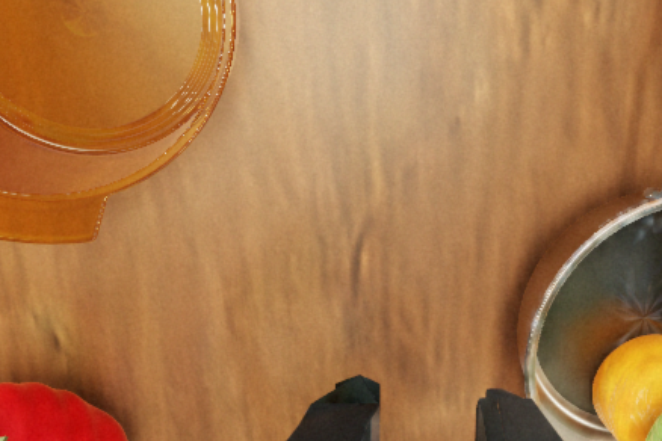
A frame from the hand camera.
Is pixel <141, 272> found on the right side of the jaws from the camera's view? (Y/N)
N
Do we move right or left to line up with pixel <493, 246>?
right
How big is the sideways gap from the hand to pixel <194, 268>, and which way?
65 millimeters left
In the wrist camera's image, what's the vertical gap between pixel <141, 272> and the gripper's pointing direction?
2 millimeters up
